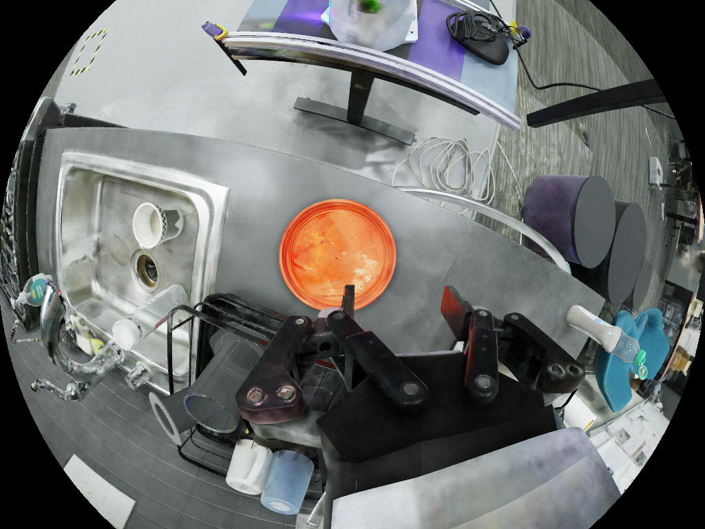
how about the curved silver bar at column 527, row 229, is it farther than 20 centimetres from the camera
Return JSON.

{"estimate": true}

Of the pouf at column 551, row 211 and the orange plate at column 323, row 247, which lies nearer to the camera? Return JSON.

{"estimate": "orange plate"}

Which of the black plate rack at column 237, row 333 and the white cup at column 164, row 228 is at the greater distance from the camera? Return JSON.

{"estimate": "white cup"}

